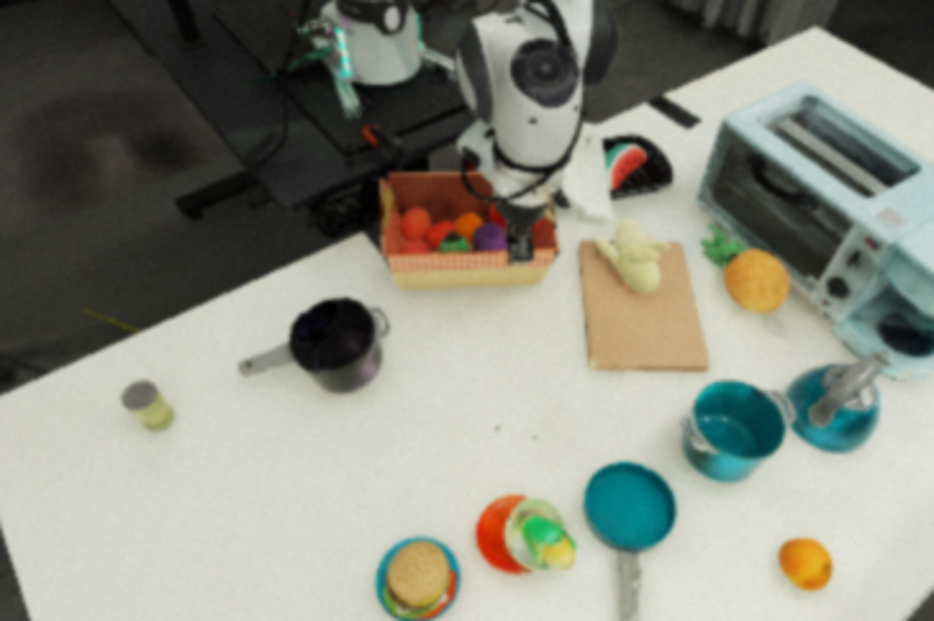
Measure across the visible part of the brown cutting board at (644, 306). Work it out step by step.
Physical size ≈ 17.7 cm
Edge pixels: (583, 306), (697, 306)
Size in the image = 697 - 583 = 114 px
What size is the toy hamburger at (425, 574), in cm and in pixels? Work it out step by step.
Physical size ≈ 8.9 cm
Edge pixels: (390, 610), (446, 554)
Size in the image = sqrt((446 - 390)^2 + (610 - 554)^2) = 79 px
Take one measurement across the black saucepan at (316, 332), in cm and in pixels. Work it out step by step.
Physical size ≈ 11.1 cm
Edge pixels: (308, 377), (323, 300)
Size in the image = sqrt((323 - 308)^2 + (377 - 300)^2) = 78 px
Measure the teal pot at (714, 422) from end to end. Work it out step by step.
Physical size ≈ 13.9 cm
Edge pixels: (693, 466), (769, 390)
Size in the image = sqrt((769 - 693)^2 + (466 - 390)^2) = 107 px
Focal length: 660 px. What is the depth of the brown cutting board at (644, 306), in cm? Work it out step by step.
Depth = focal length * physical size / size in the image = 660 * 17.7 / 114 = 102.5 cm
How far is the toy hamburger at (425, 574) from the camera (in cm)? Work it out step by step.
Depth = focal length * physical size / size in the image = 660 * 8.9 / 79 = 74.4 cm
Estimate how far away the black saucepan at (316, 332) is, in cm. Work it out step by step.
Depth = focal length * physical size / size in the image = 660 * 11.1 / 78 = 93.9 cm
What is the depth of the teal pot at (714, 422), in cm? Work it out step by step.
Depth = focal length * physical size / size in the image = 660 * 13.9 / 107 = 85.7 cm
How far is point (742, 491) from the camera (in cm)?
86.4
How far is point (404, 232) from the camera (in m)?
1.068
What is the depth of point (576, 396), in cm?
94.0
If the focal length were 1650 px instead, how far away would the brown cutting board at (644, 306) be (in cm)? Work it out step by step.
Depth = focal length * physical size / size in the image = 1650 * 17.7 / 114 = 256.2 cm
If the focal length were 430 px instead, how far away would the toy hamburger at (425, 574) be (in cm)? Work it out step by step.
Depth = focal length * physical size / size in the image = 430 * 8.9 / 79 = 48.4 cm
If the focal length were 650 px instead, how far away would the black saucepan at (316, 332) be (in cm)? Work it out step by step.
Depth = focal length * physical size / size in the image = 650 * 11.1 / 78 = 92.5 cm
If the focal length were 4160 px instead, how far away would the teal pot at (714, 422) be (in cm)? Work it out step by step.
Depth = focal length * physical size / size in the image = 4160 * 13.9 / 107 = 540.4 cm
